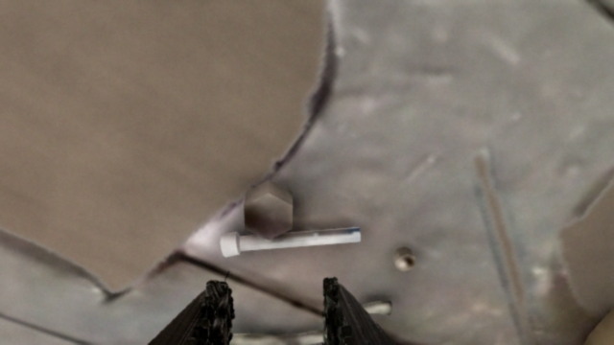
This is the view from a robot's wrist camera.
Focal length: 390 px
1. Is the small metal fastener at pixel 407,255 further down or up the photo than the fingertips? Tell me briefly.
In the photo, the small metal fastener at pixel 407,255 appears further up.
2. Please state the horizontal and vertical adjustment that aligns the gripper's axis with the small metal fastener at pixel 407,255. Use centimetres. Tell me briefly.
It's 5 centimeters right and 2 centimeters down.
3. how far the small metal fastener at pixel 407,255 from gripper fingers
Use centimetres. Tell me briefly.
6 centimeters.
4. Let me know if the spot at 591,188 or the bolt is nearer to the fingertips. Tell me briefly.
The bolt, it's closer.
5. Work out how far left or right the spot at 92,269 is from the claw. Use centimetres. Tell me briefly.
It comes to 7 centimeters left.
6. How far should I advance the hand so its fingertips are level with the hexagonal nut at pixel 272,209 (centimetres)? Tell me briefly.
4 centimeters from the fingertips.
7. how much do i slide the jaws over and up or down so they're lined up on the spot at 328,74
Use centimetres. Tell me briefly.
About 2 centimeters right and 5 centimeters up.
